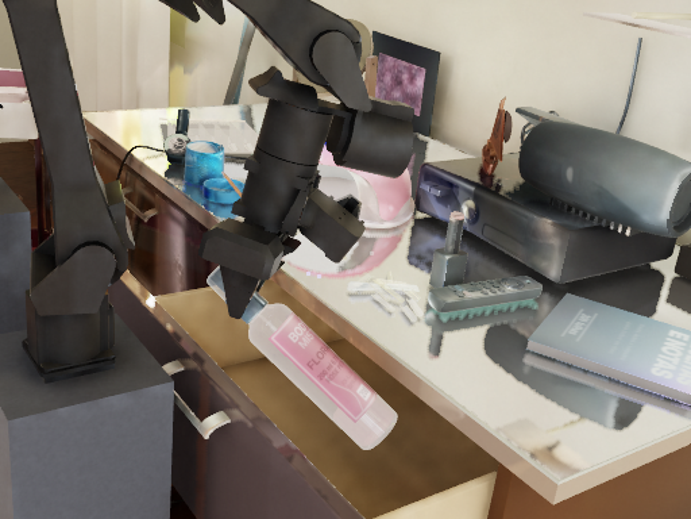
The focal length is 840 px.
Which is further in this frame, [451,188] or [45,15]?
[451,188]

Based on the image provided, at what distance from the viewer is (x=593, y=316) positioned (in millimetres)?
922

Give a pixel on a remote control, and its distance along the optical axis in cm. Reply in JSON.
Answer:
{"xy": [490, 288], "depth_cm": 94.6}

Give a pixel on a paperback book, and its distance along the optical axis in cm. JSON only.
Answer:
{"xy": [661, 356], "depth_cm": 85.4}

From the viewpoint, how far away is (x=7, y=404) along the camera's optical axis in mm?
681

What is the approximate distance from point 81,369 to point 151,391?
62mm

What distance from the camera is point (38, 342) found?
2.327ft

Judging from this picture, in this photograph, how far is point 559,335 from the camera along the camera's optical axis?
0.871 meters

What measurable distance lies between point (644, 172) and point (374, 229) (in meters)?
0.358

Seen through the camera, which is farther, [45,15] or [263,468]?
[263,468]

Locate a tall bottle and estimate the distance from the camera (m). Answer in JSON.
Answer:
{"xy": [339, 396], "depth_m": 0.765}

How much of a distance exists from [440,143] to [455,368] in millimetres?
839

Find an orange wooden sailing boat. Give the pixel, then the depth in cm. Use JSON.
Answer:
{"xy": [504, 125], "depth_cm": 118.7}

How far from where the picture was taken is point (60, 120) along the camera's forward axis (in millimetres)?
646

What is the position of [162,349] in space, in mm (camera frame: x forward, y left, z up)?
(902, 196, -96)

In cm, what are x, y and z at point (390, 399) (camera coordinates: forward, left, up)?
(110.0, -5.9, -18.2)

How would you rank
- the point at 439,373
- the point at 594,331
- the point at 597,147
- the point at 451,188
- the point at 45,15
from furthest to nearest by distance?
the point at 451,188 > the point at 597,147 > the point at 594,331 > the point at 439,373 > the point at 45,15

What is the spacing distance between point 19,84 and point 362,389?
89.3 centimetres

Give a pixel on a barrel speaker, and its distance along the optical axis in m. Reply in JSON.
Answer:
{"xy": [599, 160], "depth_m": 0.971}

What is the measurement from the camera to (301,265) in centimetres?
99.8

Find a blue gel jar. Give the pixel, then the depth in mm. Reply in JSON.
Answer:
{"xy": [211, 161], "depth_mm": 1204}

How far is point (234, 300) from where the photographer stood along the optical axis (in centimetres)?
75.6

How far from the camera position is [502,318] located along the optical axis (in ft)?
3.036
